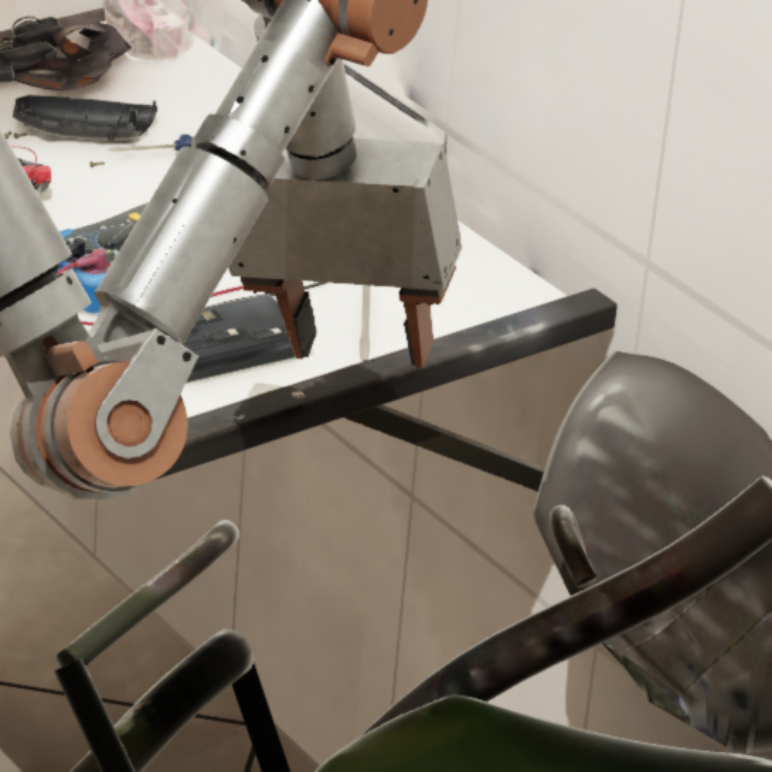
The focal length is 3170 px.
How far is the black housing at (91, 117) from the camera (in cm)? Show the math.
Real size ≈ 11.3 cm
Edges: (12, 114), (152, 121)
Size in pixels = √((152 − 12)² + (121 − 114)²) = 140 px
Depth = focal length × real size ÷ size in pixels = 3170 × 11.3 ÷ 140 = 255.9 cm
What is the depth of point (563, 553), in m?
2.18
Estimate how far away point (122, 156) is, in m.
2.48
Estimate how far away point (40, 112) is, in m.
2.52
